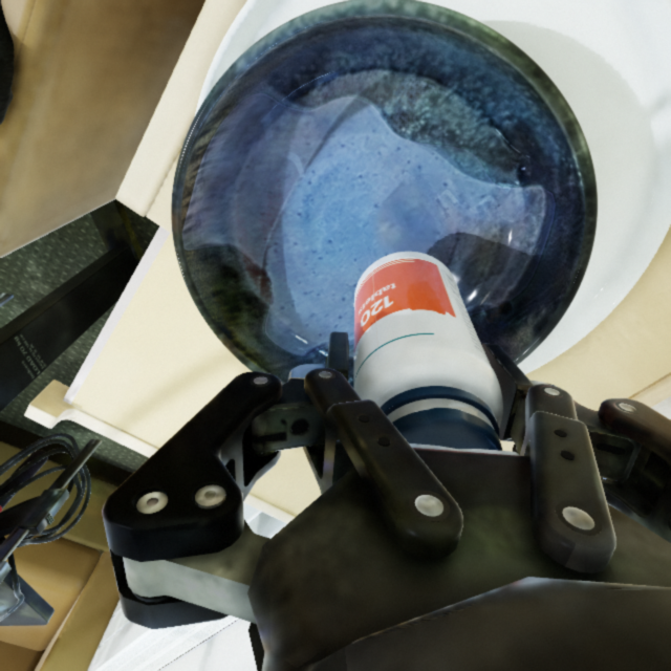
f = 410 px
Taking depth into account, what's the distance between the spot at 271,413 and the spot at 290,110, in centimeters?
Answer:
14.8 centimeters
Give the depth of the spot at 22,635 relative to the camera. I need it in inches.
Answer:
53.4 inches
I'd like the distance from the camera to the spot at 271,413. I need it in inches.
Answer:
4.5 inches
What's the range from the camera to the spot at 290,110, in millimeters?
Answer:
190 millimeters
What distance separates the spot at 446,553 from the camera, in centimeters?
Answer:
6.6 centimeters
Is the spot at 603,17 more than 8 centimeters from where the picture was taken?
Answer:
Yes
